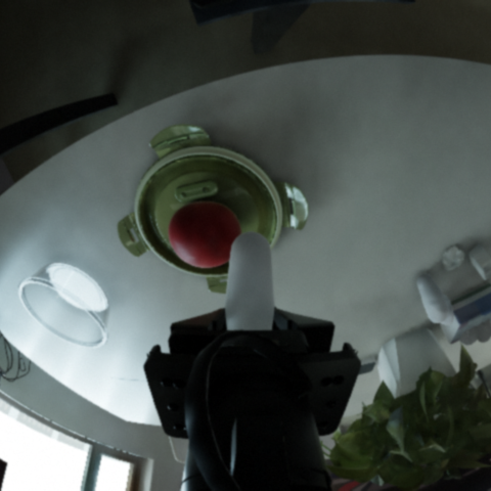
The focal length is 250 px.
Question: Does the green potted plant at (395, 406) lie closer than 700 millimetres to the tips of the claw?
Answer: yes

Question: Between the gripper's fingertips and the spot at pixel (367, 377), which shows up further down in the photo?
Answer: the spot at pixel (367, 377)

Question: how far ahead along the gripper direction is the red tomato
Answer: approx. 29 millimetres

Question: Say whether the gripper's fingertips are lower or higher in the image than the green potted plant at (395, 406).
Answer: higher

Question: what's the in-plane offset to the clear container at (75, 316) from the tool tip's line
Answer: 316 millimetres left, 119 millimetres down

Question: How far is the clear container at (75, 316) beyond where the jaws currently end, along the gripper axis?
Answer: approx. 157 millimetres

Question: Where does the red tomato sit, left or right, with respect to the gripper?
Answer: left

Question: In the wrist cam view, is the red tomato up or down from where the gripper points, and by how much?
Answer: 70 millimetres up

